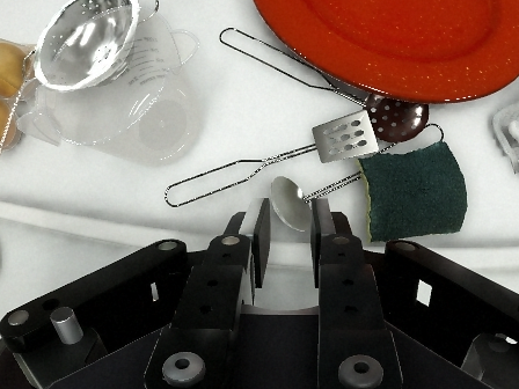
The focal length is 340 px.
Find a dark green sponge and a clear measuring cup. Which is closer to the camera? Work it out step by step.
Dark green sponge: at (417, 205), depth ≈ 20.3 cm
Clear measuring cup: at (148, 92), depth ≈ 23.6 cm
Comparison: 20.3 < 23.6
Closer: dark green sponge
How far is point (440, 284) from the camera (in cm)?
7.7
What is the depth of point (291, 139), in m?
0.23
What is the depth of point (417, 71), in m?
0.22
